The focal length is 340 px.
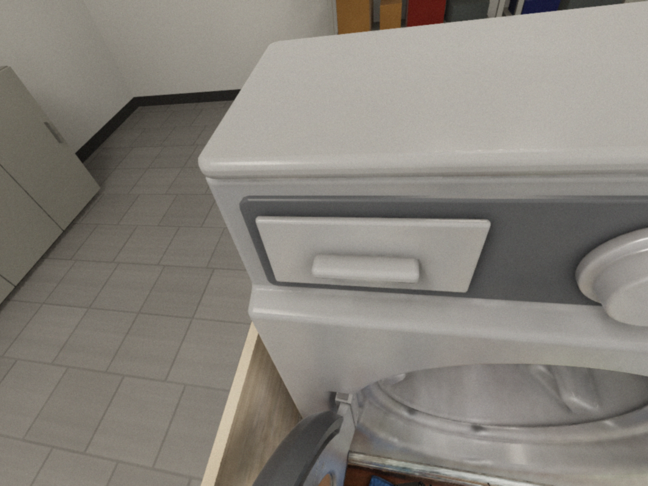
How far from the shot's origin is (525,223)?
140 mm

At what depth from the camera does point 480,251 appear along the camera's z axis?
14.9 cm

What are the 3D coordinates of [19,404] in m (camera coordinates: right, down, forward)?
(-1.337, 0.706, 1.420)

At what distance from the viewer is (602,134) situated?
121 mm

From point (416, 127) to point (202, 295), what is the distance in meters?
1.737

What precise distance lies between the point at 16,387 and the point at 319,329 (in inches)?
78.06

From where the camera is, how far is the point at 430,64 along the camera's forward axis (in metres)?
0.174

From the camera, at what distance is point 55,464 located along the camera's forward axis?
1.251 metres

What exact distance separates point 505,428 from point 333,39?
412 mm

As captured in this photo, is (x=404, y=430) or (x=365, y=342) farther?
(x=404, y=430)

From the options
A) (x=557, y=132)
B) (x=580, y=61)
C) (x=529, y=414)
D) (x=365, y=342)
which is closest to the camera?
(x=557, y=132)

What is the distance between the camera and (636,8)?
18.8 cm

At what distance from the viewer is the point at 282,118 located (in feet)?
0.509

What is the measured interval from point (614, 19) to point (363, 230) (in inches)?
6.72

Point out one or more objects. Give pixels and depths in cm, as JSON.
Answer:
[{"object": "washing machine soap drawer", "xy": [388, 265], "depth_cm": 15.5}]

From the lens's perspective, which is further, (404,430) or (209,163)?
(404,430)

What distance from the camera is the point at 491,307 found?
7.27 inches

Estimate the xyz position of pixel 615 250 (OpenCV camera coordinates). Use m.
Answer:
(0.109, 0.003, 0.137)
